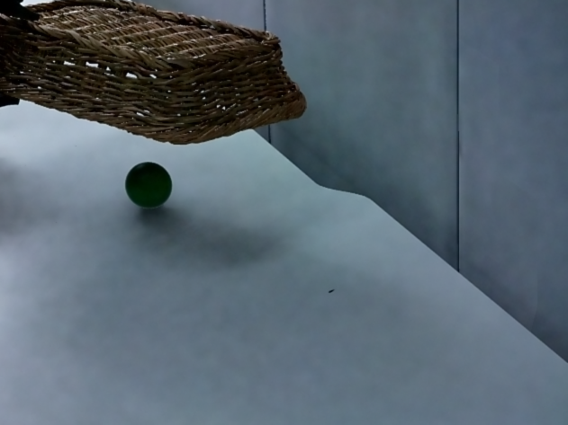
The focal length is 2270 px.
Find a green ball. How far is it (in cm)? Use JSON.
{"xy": [142, 177], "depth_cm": 211.4}
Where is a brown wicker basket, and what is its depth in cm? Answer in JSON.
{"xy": [197, 53], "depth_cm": 199.2}
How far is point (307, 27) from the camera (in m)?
2.25
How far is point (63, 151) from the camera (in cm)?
227.0
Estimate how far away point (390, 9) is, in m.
2.07
